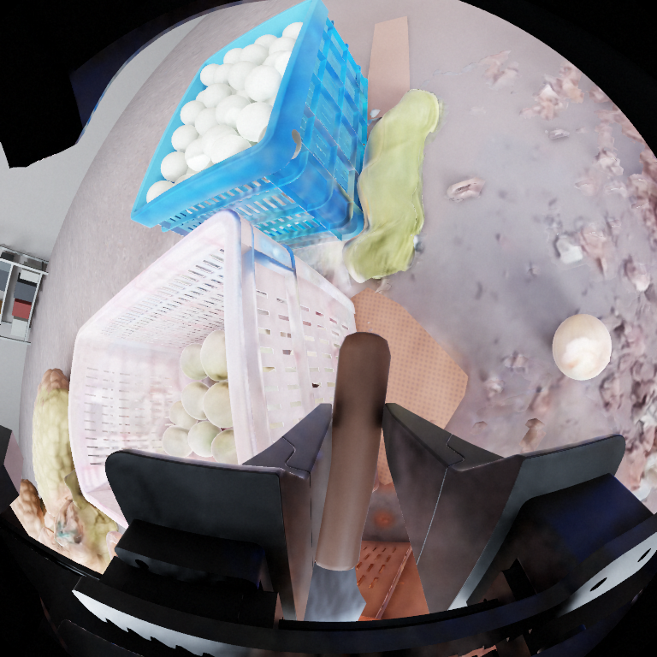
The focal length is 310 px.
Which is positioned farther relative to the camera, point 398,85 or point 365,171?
point 398,85

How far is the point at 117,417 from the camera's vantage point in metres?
0.530

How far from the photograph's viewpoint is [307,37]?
34.9 cm

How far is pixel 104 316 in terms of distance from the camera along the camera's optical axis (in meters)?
0.445

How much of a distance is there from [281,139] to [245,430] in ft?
1.041

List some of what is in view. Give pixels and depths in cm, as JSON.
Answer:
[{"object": "yellow-green sack", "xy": [390, 184], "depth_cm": 47.9}, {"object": "flat pinkish-brown strip", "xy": [388, 41], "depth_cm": 61.3}, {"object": "pink basket", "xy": [260, 252], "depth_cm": 29.5}]

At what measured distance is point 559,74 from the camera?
370 millimetres

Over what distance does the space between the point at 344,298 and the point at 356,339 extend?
36.9 centimetres

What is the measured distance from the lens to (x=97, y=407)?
49.5 centimetres

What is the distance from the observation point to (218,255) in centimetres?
34.2

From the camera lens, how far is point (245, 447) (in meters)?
0.219

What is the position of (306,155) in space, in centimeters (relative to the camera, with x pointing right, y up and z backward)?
(-2.9, 23.4, -37.3)

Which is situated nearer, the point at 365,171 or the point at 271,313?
the point at 271,313

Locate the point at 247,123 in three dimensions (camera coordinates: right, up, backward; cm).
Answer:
(-10.9, 27.6, -34.4)

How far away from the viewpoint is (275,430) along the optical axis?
270 millimetres

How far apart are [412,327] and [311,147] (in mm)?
311

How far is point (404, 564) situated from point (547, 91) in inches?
33.07

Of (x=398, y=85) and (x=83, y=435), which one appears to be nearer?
(x=83, y=435)
